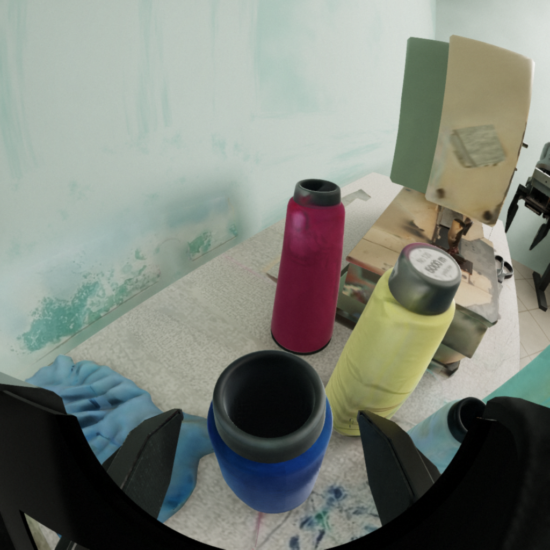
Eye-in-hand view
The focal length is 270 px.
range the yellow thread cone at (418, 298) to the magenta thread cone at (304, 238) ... 11 centimeters
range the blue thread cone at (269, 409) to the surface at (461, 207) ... 23 centimeters
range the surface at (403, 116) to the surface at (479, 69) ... 9 centimeters
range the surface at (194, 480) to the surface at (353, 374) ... 15 centimeters
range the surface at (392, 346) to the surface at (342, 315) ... 18 centimeters
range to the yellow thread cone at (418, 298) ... 11 centimeters
